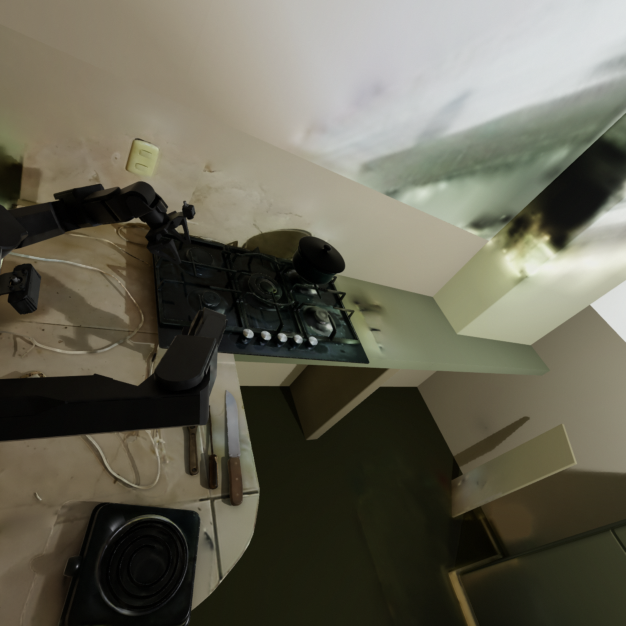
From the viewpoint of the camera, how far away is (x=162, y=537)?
783 millimetres

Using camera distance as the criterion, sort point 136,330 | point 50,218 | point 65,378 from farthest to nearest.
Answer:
point 136,330
point 50,218
point 65,378

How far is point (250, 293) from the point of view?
1.339m

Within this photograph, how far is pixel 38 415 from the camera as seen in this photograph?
0.568m

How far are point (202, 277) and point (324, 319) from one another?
1.608 feet

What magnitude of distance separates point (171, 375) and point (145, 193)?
528 millimetres

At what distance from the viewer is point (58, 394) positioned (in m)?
0.583

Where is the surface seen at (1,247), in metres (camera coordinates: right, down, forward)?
(-0.631, -0.132, 0.768)

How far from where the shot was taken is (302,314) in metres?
1.509

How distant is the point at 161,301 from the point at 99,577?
0.706 m

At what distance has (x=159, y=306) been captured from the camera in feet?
3.771

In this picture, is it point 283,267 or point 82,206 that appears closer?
point 82,206

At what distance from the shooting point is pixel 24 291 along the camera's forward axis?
2.160 ft

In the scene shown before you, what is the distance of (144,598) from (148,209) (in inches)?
32.40

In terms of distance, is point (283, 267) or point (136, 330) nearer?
point (136, 330)

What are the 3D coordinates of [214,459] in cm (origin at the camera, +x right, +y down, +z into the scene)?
(-25.3, 37.9, 97.5)

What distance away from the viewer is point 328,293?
1.711 m
